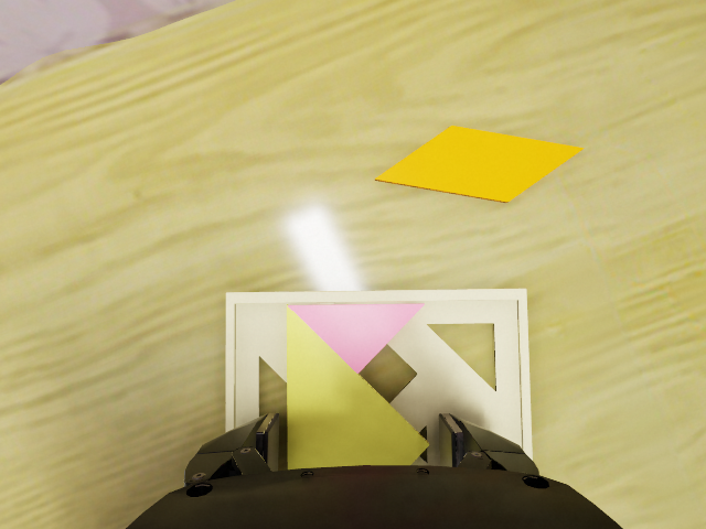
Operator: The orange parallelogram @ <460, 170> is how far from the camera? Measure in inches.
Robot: 7 inches.
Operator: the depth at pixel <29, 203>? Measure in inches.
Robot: 7 inches.
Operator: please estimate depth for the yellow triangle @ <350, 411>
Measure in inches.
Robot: 6 inches.
